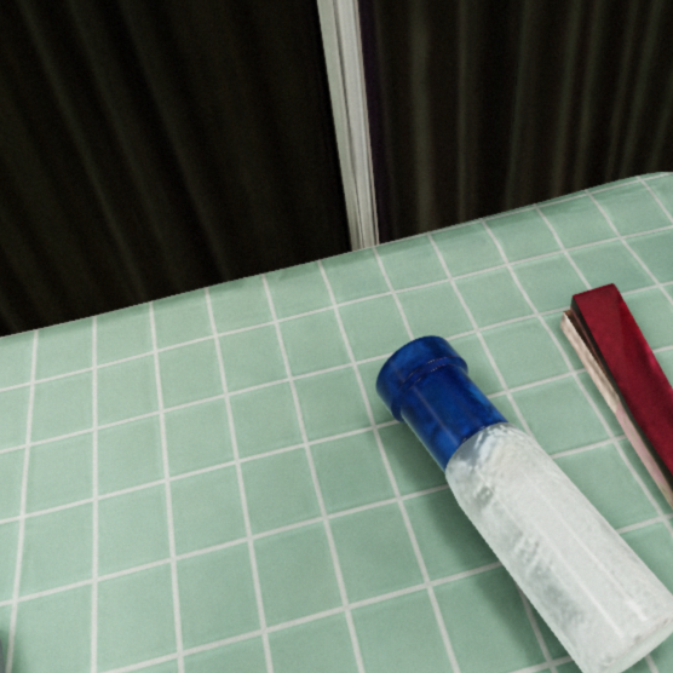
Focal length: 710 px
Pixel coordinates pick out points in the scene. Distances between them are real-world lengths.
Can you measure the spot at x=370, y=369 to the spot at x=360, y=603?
About 13.7 cm.
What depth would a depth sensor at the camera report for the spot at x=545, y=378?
About 39.3 cm.
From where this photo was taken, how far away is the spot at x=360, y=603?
About 32.2 cm.
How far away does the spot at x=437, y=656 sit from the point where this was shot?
About 30.2 cm.
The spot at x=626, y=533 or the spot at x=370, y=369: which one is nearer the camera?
The spot at x=626, y=533.
